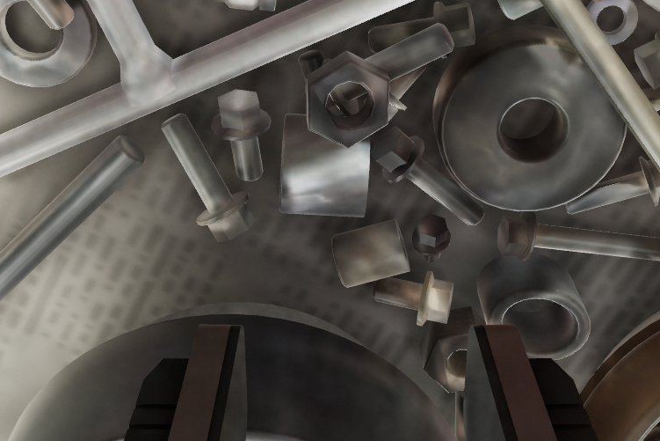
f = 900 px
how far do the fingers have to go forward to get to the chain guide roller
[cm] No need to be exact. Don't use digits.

six centimetres

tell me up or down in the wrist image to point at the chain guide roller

up

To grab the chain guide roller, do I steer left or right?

right

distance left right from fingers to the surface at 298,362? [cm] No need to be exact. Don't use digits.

one centimetre to the left

